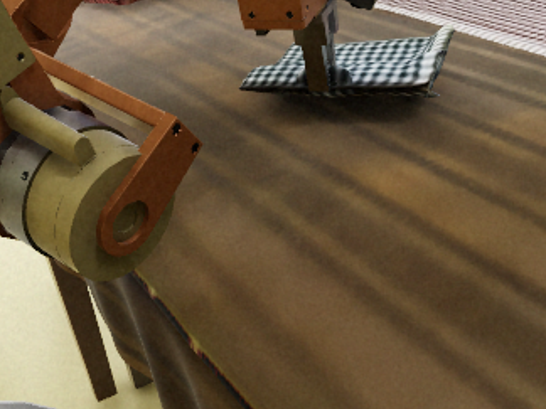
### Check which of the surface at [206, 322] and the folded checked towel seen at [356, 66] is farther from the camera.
The folded checked towel seen at [356, 66]

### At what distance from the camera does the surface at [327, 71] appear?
625 mm

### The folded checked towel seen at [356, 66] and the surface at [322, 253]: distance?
217 mm

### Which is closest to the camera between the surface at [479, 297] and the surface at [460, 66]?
The surface at [479, 297]

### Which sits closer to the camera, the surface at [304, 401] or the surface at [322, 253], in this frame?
The surface at [304, 401]

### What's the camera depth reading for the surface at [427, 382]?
375 mm

